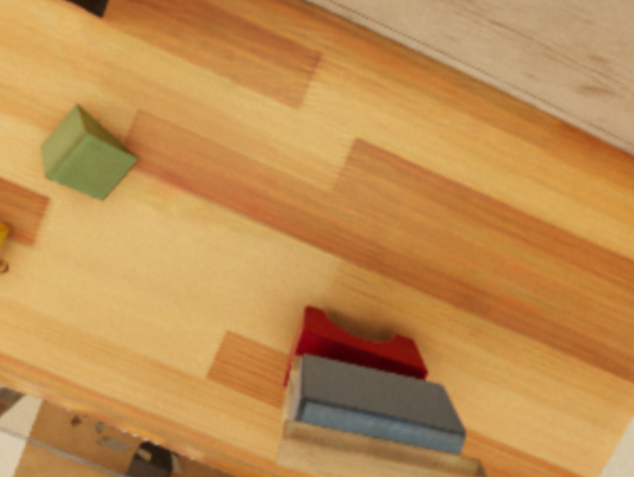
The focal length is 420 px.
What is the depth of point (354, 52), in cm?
20.2
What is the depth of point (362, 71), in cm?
20.3
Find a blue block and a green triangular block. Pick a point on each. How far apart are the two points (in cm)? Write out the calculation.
Blue block: at (422, 426), depth ≈ 14.4 cm
Green triangular block: at (101, 169), depth ≈ 20.0 cm
Gap in the image plane ≈ 16.7 cm
Depth gap = 20.0 - 14.4 = 5.6 cm
Distance = √(gap in the image plane² + depth gap²) = √(16.7² + 5.6²) = 17.6 cm
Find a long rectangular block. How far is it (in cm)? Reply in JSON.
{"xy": [337, 461], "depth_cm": 13.4}
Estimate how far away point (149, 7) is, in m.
0.20
